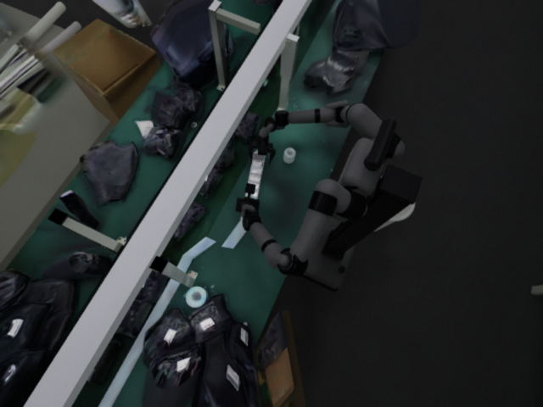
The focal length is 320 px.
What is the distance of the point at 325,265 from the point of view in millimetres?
2027

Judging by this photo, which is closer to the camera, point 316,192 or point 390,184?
point 316,192

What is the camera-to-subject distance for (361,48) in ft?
6.11

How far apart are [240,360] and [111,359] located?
532 millimetres

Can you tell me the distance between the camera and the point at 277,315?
1396 millimetres

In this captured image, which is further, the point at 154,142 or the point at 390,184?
the point at 154,142

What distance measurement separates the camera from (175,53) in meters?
1.64

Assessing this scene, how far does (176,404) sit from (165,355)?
0.618 ft

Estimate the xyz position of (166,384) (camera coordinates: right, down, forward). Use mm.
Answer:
(-390, 674, 1183)

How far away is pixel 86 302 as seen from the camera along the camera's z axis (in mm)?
1375

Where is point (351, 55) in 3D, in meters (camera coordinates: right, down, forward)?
(0.472, -0.871, 1.870)

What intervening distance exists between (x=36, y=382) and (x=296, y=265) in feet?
3.67

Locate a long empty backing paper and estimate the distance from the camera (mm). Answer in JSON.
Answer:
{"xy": [128, 360], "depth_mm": 1310}

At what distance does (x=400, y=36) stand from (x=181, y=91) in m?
1.31

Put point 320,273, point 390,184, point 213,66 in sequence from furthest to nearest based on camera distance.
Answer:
point 320,273 → point 213,66 → point 390,184

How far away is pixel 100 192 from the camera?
1.51m

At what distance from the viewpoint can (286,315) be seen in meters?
1.45

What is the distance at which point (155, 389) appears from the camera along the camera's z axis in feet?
3.93
